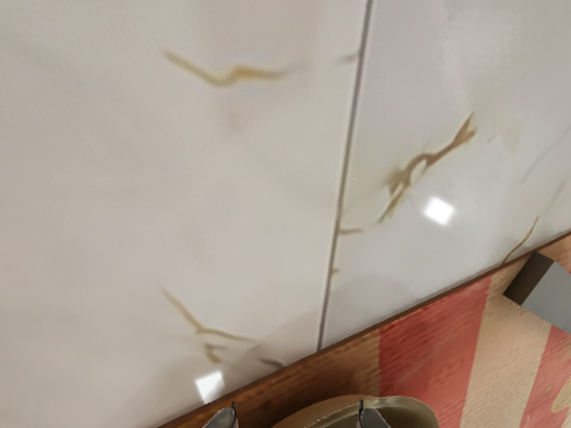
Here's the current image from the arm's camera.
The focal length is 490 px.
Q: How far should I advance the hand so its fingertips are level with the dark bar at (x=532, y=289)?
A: 178 mm
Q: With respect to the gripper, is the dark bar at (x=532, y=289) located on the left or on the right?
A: right
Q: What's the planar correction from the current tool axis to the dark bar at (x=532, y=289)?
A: right by 147 mm, down by 55 mm
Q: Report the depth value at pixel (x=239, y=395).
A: 236 mm
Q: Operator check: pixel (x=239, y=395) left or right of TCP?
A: left
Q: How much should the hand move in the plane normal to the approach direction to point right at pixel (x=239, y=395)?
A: left by 28 mm, down by 68 mm
